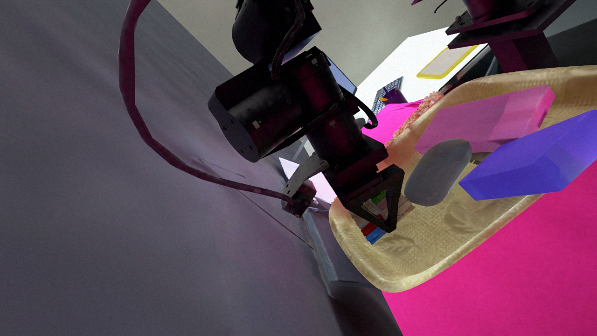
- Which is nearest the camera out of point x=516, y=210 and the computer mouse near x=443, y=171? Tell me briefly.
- Point x=516, y=210, by the look of it.
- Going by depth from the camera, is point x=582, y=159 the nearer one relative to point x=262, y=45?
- Yep.
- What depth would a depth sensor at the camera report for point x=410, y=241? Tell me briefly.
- Looks like 28.8 cm.
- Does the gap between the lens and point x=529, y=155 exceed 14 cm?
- Yep.
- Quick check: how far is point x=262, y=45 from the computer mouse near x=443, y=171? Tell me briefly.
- Approximately 22.8 cm.
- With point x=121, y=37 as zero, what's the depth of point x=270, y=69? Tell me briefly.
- I'd say 12.6 cm.
